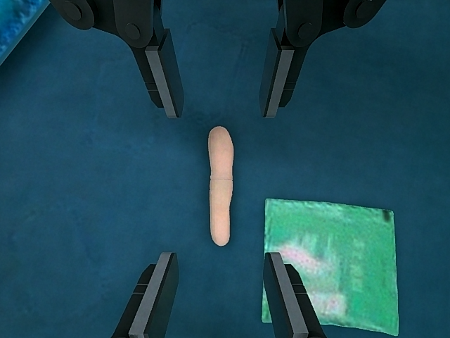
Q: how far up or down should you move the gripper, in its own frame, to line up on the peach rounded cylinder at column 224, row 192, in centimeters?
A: 2 centimeters up
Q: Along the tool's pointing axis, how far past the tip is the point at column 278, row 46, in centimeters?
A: around 2 centimeters
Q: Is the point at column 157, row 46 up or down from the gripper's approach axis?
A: up
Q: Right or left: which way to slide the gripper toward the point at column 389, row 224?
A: right
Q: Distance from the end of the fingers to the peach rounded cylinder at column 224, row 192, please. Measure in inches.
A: around 2 inches
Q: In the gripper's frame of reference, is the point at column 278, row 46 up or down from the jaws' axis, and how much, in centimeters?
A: 10 centimeters up
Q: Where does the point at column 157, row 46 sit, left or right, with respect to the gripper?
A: left
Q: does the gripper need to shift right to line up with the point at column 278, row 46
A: yes
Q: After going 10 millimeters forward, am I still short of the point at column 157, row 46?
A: yes
